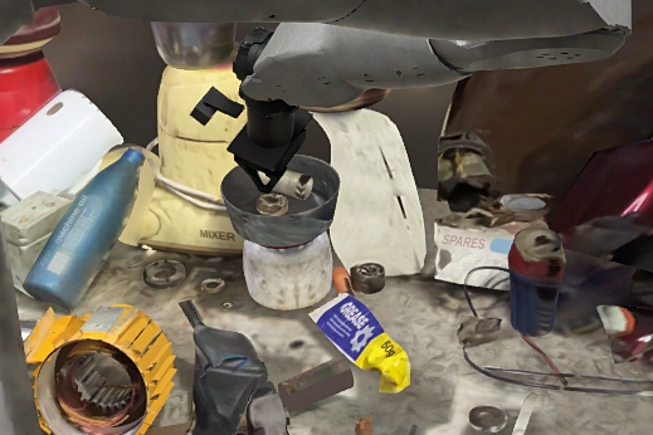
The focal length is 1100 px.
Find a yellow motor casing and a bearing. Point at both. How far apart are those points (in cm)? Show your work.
Yellow motor casing: at (106, 424), depth ≈ 123.2 cm
Bearing: at (370, 277), depth ≈ 150.9 cm
Gap across the image ≈ 33.7 cm
Depth gap = 150.9 - 123.2 = 27.7 cm
Total distance = √(gap across the image² + depth gap²) = √(33.7² + 27.7²) = 43.6 cm
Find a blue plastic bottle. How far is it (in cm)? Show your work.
Location: (64, 287)
Edges: (46, 301), (130, 161)
Size in pixels = √((130 - 46)² + (301 - 161)²) = 163 px
True size ≈ 23.2 cm
Distance from the camera = focal length · true size / size in pixels = 1100 · 23.2 / 163 = 156.6 cm
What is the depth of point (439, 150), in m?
1.543
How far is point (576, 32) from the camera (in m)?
0.835
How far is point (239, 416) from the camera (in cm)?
125.2
